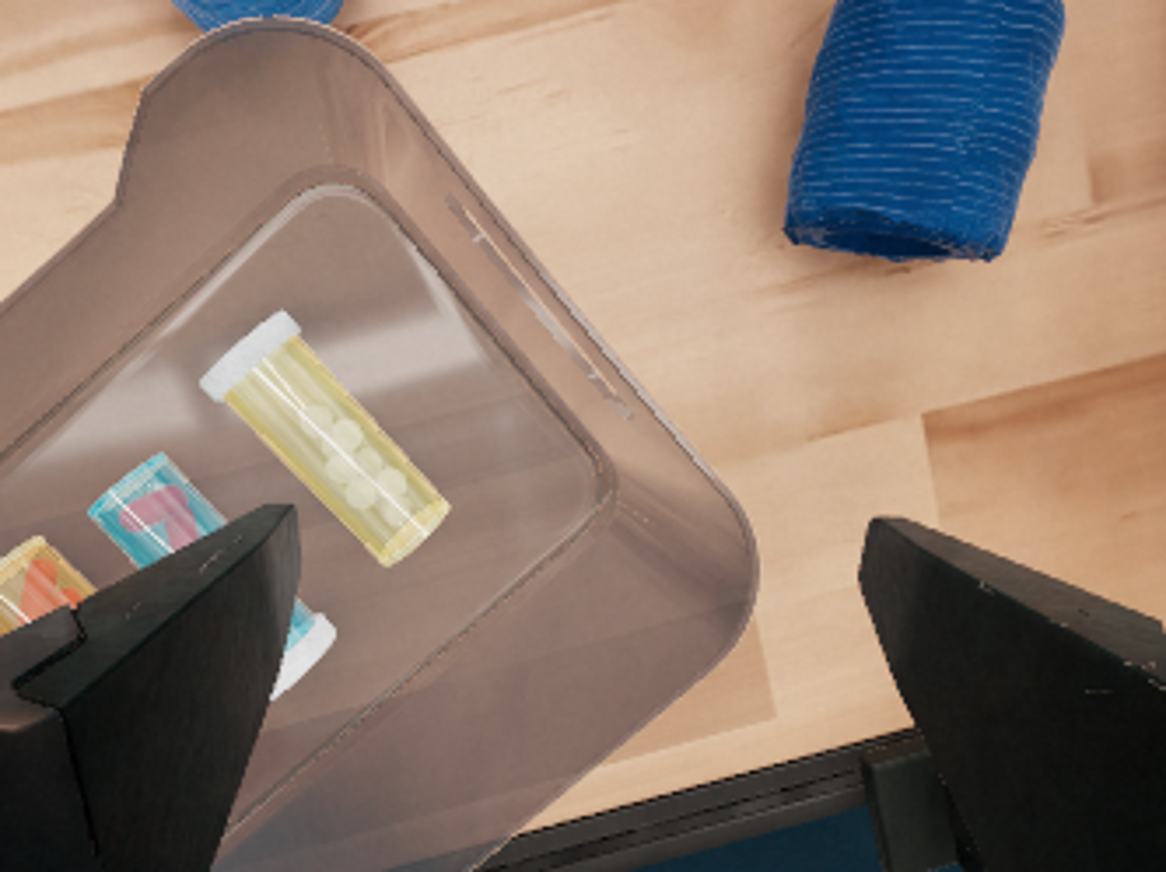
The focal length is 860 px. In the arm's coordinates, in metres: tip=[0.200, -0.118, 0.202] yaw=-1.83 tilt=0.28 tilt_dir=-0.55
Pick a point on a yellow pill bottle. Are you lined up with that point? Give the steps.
Yellow pill bottle: pixel (386, 502)
Going straight down, the gripper lands at: (500, 435)
Error right in the image ~ -0.029 m
Error up in the image ~ -0.013 m
Image right, in the arm's axes = (cos(yaw), sin(yaw)) = (cos(-1.83), sin(-1.83)) = (-0.256, -0.967)
Image up, in the arm's axes = (-sin(yaw), cos(yaw)) = (0.967, -0.256)
Move = error right * image right + error up * image up = -0.029 * (-0.256, -0.967) + (-0.013) * (0.967, -0.256) = (-0.005, 0.031) m
Target = tip + move = (0.200, -0.118) + (-0.005, 0.031) = (0.195, -0.087) m
Distance to move = sqrt((-0.005)**2 + 0.031**2) = 0.031 m
Lined up (within 0.02 m)? 0.031 >= 0.02, so no
